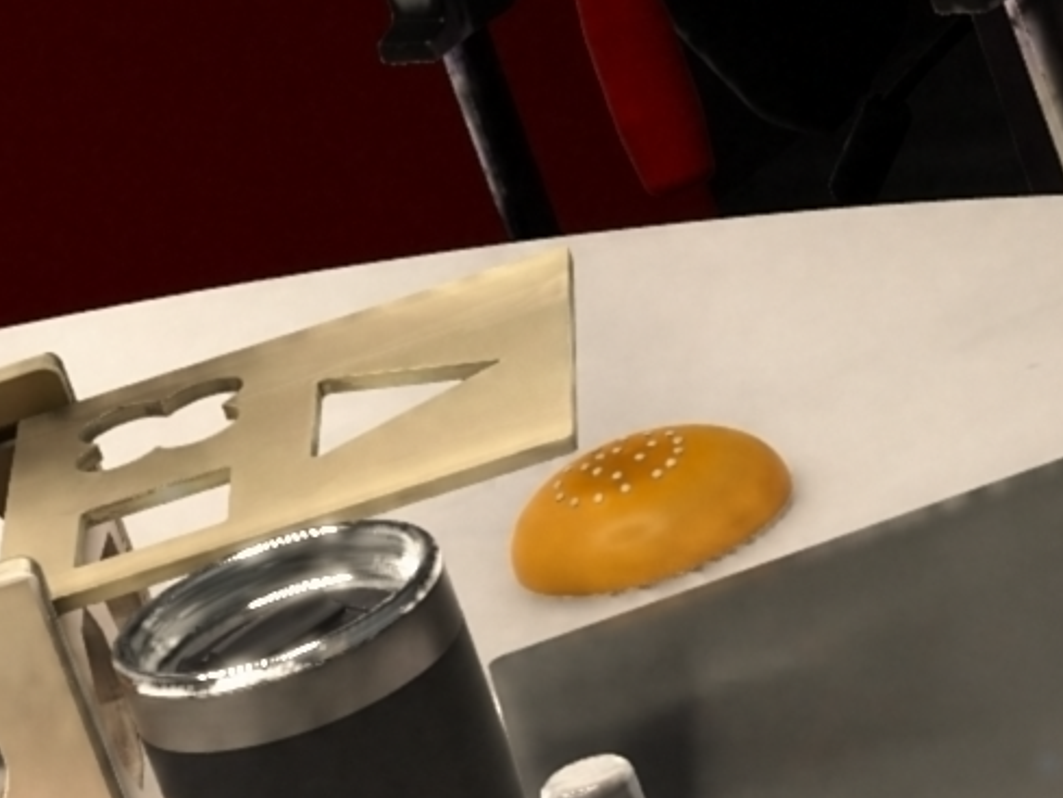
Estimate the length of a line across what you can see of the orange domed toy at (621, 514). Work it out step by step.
Physical span ≈ 7.1 cm
Edge pixels: (510, 551), (783, 461)
Apparent span = sqrt((783 - 510)^2 + (551 - 461)^2) = 287 px
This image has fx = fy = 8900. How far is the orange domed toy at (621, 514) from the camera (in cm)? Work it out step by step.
Distance from the camera = focal length * physical span / apparent span = 8900 * 7.1 / 287 = 220.2 cm
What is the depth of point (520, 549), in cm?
219.5
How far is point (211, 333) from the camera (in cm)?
246.2
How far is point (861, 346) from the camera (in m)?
2.274
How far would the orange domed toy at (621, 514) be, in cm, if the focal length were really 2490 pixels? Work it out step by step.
Distance from the camera = focal length * physical span / apparent span = 2490 * 7.1 / 287 = 61.6 cm
